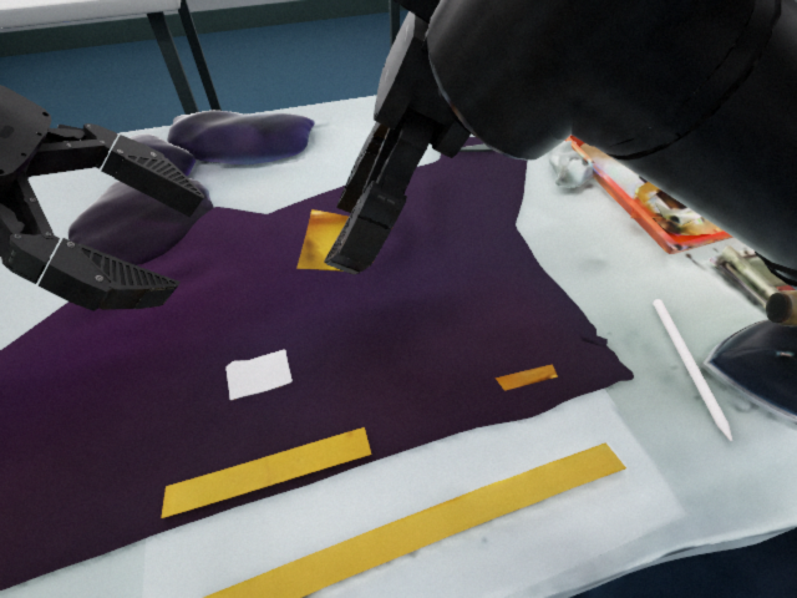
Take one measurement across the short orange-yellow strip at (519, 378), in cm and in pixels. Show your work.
Real size ~ 5.7 cm
Edge pixels: (499, 384), (555, 370)
Size in pixels = sqrt((555 - 499)**2 + (384 - 370)**2) = 58 px
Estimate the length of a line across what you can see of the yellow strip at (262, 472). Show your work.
Real size ~ 16.8 cm
Edge pixels: (163, 502), (368, 441)
Size in pixels = sqrt((368 - 163)**2 + (502 - 441)**2) = 214 px
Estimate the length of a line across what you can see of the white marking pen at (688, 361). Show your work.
Real size ~ 15.2 cm
Edge pixels: (656, 300), (731, 441)
Size in pixels = sqrt((731 - 656)**2 + (441 - 300)**2) = 160 px
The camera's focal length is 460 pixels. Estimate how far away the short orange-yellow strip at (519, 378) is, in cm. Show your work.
Distance from the camera = focal length * real size / size in pixels = 460 * 5.7 / 58 = 45.2 cm
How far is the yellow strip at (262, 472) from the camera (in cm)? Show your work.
Distance from the camera = focal length * real size / size in pixels = 460 * 16.8 / 214 = 36.1 cm
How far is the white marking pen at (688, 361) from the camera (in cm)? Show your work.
Distance from the camera = focal length * real size / size in pixels = 460 * 15.2 / 160 = 43.7 cm
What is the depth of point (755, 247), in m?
0.221
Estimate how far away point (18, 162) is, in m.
0.282
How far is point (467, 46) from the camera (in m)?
0.160
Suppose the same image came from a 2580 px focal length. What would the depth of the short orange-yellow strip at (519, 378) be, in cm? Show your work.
Distance from the camera = focal length * real size / size in pixels = 2580 * 5.7 / 58 = 253.6 cm
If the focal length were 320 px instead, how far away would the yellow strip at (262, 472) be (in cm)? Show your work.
Distance from the camera = focal length * real size / size in pixels = 320 * 16.8 / 214 = 25.1 cm
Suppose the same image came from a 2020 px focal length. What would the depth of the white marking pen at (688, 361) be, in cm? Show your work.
Distance from the camera = focal length * real size / size in pixels = 2020 * 15.2 / 160 = 191.9 cm
